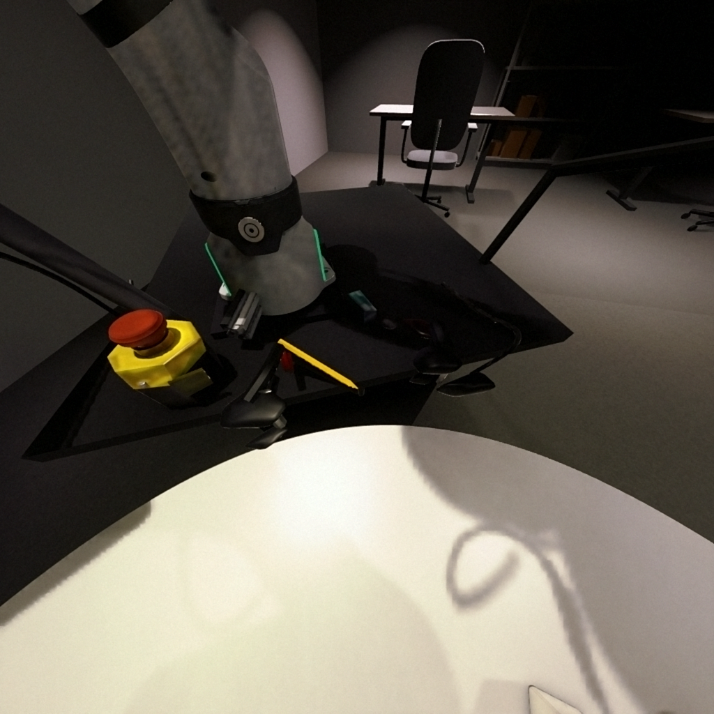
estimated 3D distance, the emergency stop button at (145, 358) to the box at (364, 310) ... 247 millimeters.
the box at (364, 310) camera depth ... 310 millimeters.
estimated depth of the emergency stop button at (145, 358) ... 204 millimeters.
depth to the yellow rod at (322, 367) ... 253 millimeters.
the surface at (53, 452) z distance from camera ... 226 millimeters.
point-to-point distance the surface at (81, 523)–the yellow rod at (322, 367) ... 1292 millimeters.
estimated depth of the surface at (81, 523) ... 804 millimeters.
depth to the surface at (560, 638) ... 186 millimeters.
